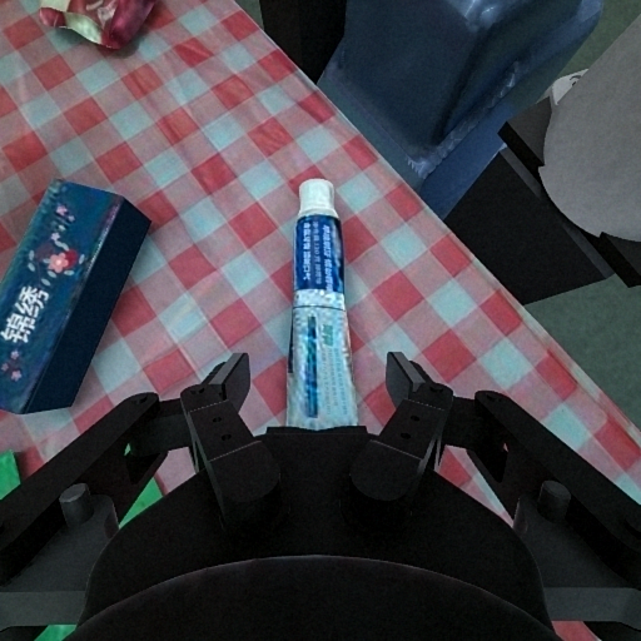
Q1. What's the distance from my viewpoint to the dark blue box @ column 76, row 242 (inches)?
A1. Approximately 7.6 in

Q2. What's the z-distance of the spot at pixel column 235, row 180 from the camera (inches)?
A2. Approximately 9.6 in

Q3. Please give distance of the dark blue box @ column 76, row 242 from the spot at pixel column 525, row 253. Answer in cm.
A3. Approximately 38.5 cm

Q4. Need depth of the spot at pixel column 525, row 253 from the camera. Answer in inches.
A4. Approximately 11.1 in

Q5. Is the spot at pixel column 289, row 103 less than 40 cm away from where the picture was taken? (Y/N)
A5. Y

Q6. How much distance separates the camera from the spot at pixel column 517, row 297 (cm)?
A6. Approximately 32.2 cm

